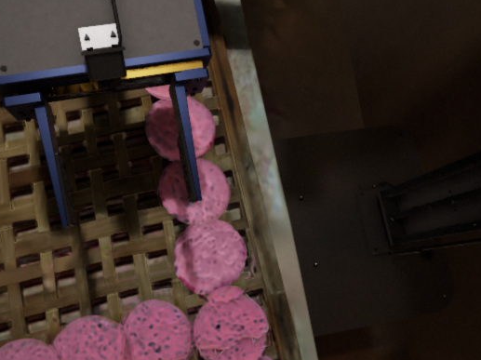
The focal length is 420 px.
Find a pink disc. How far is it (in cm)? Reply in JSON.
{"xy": [212, 252], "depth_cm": 46.7}
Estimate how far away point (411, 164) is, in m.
1.15
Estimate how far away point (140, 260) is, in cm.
46.2
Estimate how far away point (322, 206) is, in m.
1.10
